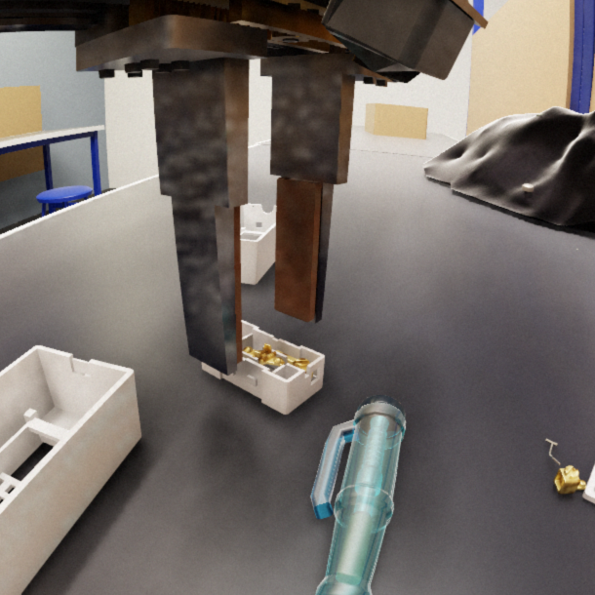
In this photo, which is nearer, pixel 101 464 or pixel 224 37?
pixel 224 37

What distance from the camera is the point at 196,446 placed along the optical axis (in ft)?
0.38

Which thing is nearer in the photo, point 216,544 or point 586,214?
point 216,544

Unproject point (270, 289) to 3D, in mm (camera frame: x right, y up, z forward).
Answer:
(-13, 4, 215)

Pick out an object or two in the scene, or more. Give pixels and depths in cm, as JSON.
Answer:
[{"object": "white housing", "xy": [30, 409], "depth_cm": 10.6}, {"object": "clear blue screwdriver", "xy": [352, 523], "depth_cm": 8.1}]

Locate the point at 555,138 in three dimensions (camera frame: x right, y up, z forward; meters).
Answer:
(0.284, 0.173, 0.407)

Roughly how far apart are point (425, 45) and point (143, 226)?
0.911 feet

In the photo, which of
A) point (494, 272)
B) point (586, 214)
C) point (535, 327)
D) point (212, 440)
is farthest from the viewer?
point (586, 214)

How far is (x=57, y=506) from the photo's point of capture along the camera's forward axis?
78 mm

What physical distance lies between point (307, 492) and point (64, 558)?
6.0 centimetres

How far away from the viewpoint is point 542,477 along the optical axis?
10.4 cm

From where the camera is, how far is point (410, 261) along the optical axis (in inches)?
10.26

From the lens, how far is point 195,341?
0.402 feet

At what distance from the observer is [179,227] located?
108 millimetres

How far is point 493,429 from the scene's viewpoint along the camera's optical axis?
0.407ft

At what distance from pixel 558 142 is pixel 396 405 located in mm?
439

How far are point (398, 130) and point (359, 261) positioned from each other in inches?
56.67

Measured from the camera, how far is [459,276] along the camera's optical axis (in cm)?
24.2
